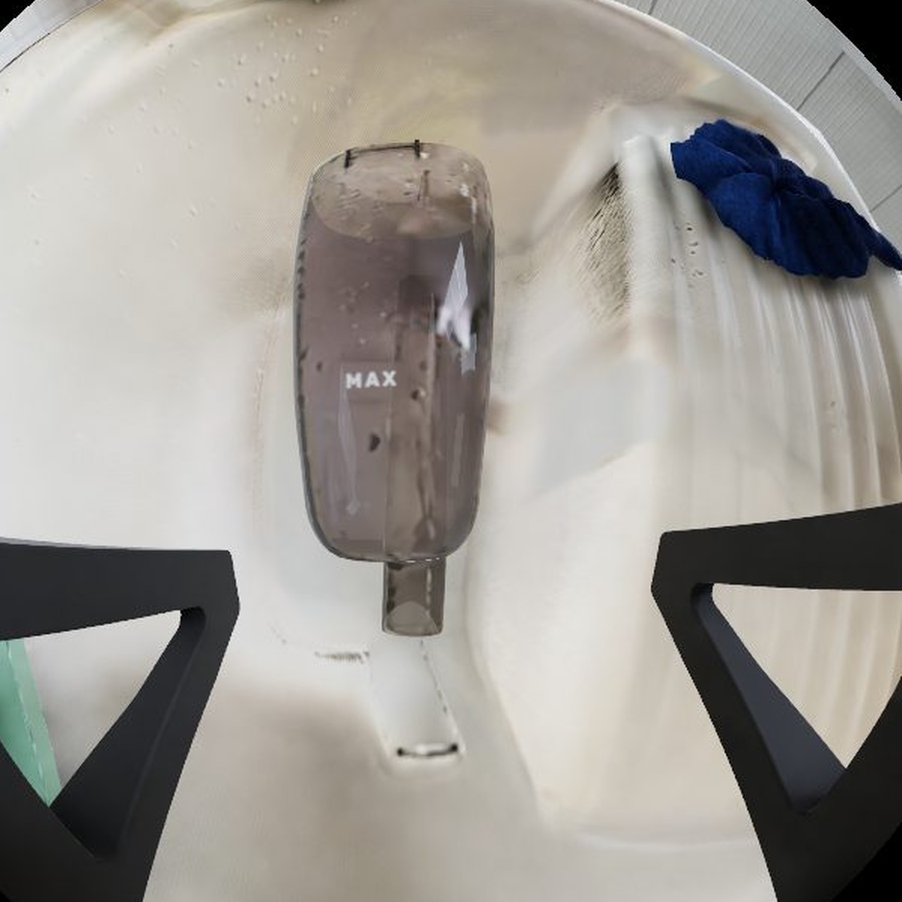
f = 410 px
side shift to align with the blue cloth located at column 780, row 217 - 18 cm to the right
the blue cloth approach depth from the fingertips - 8 cm
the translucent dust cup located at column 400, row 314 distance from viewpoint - 18 cm
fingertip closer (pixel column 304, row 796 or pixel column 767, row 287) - Pixel column 304, row 796
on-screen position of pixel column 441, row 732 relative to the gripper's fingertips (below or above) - Below
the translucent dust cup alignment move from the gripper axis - 2 cm to the left, 7 cm up
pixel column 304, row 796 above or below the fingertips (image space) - Below
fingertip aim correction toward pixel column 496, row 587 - 4 cm to the right, 7 cm down
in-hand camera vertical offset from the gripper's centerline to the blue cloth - 14 cm up
